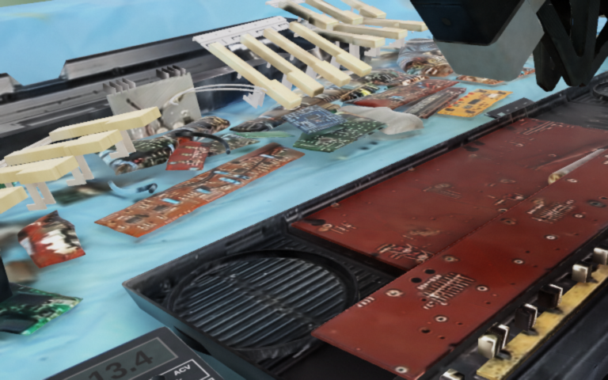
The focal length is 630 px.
If I'm looking through this camera, how far away is the blue board @ (x=308, y=118)? Answer in a sentence. Answer: The blue board @ (x=308, y=118) sits 23.3in from the camera.
What is the range offset of the spot at (x=336, y=53) behind the spot at (x=592, y=40)? Answer in a sentence. Answer: Along the optical axis, the spot at (x=336, y=53) lies beyond the spot at (x=592, y=40) by 16.3in.
Please estimate how far the green board @ (x=17, y=309) lies from the blue board @ (x=308, y=118). Answer in a sentence. Answer: The segment joining the green board @ (x=17, y=309) and the blue board @ (x=308, y=118) has a length of 12.8in.
what is distance of the green board @ (x=17, y=309) to the camera
Answer in a sentence. Answer: In this image, the depth of the green board @ (x=17, y=309) is roughly 13.6in.
I want the depth gap: how far behind the spot at (x=503, y=354) is the spot at (x=298, y=280)? Answer in a sentence. Answer: The front-to-back separation from the spot at (x=503, y=354) back to the spot at (x=298, y=280) is 3.9in.
Which of the spot at (x=73, y=166) and the spot at (x=12, y=131) is the camera farther from? Answer in a sentence. Answer: Between the spot at (x=12, y=131) and the spot at (x=73, y=166), the one that lies farther from the camera is the spot at (x=12, y=131).
Depth reading at the spot at (x=500, y=359)? Answer in a sentence. Answer: The spot at (x=500, y=359) lies at roughly 10.2in from the camera.
